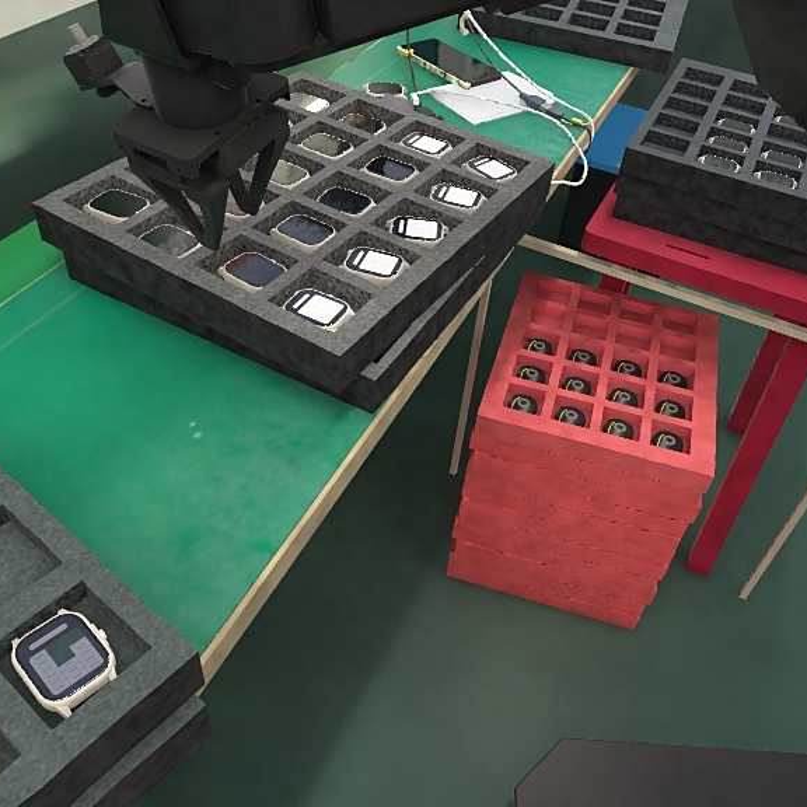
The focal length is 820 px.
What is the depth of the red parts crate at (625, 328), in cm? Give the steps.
Real size ≈ 32.9 cm
Edge pixels: (498, 348), (715, 405)
Apparent size = √((715 − 498)² + (405 − 348)²) = 224 px
Distance = focal length × real size / apparent size = 820 × 32.9 / 224 = 120.4 cm
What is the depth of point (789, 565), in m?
1.507
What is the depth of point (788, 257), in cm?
109.8
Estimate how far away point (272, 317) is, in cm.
59.9
